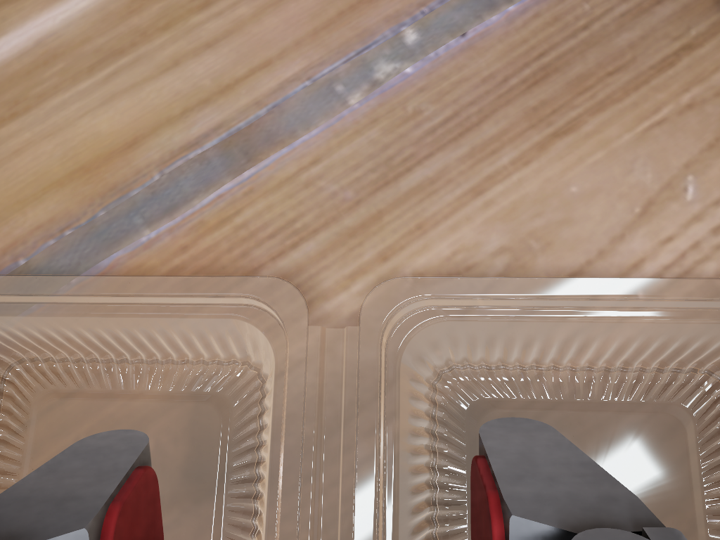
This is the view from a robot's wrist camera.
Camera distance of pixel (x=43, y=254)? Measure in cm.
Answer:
22.2 cm.
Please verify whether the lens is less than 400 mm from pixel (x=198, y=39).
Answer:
Yes.
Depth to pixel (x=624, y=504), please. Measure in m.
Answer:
0.115 m.
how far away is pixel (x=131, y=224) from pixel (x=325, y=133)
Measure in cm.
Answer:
7.9 cm.
